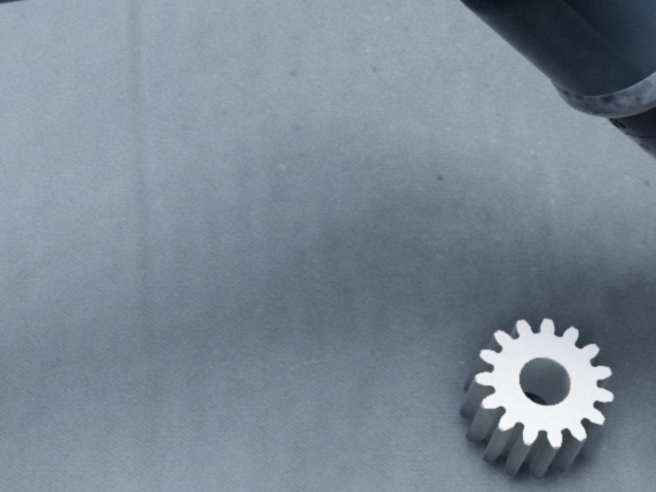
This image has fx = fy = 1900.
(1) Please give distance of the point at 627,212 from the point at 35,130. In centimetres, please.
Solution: Around 19.4 cm
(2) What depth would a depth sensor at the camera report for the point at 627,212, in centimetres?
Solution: Around 62.2 cm
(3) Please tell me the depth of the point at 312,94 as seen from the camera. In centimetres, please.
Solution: Around 62.9 cm
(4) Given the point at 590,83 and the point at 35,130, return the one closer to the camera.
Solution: The point at 590,83
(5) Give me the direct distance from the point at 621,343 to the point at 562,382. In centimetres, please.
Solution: Around 3.9 cm
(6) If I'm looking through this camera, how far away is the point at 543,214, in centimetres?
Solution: Around 61.8 cm
